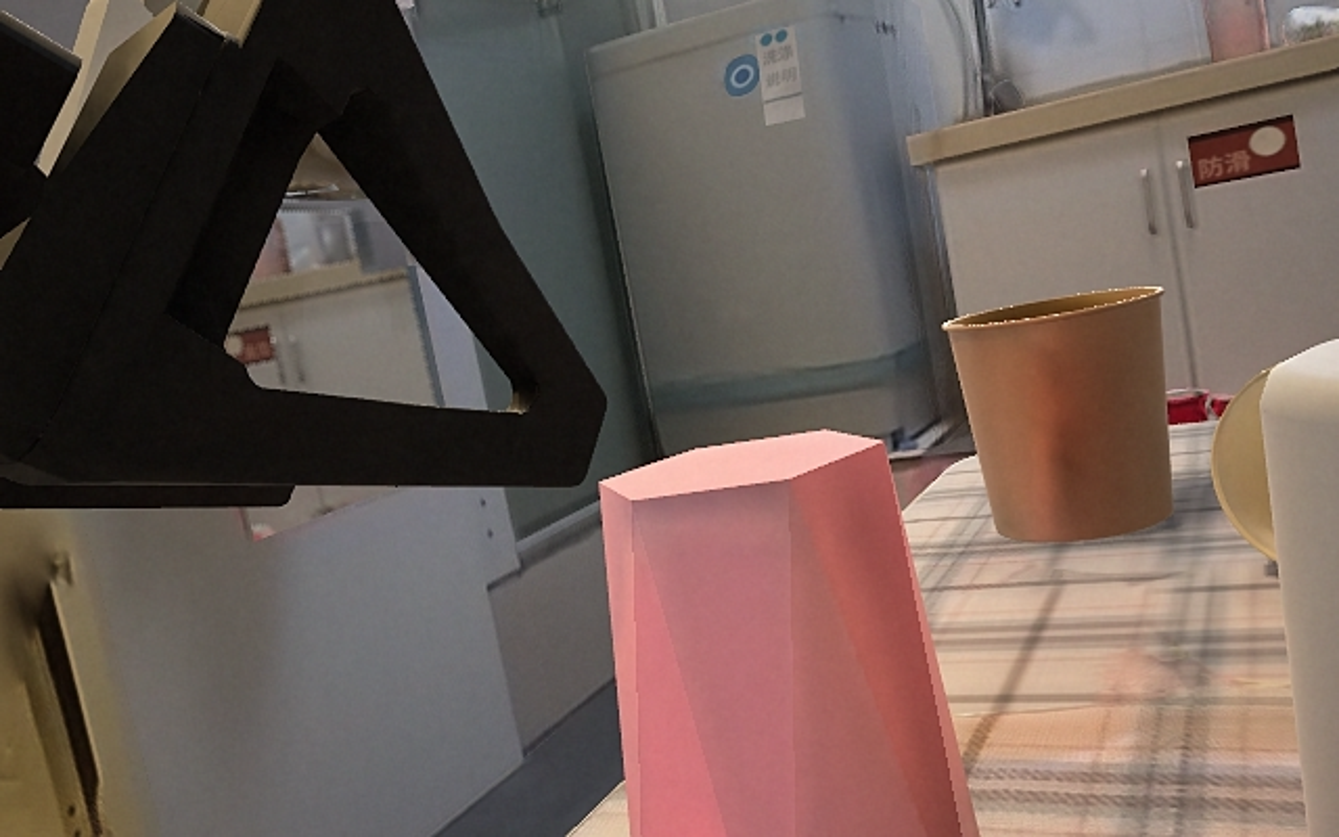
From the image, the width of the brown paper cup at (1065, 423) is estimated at 77 millimeters.
